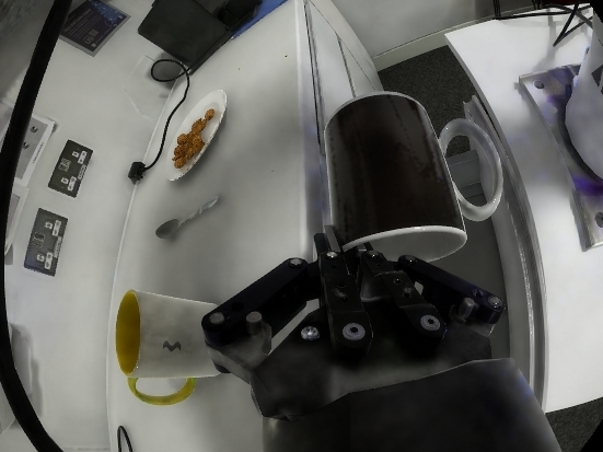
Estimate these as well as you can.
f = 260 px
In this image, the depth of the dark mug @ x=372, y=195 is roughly 0.131 meters.
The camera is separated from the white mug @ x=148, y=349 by 0.160 meters.
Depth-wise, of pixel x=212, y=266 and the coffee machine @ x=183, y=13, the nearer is pixel x=212, y=266.
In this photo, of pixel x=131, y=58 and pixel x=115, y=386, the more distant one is pixel x=131, y=58.
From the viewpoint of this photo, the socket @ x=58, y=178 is 0.431 meters away.
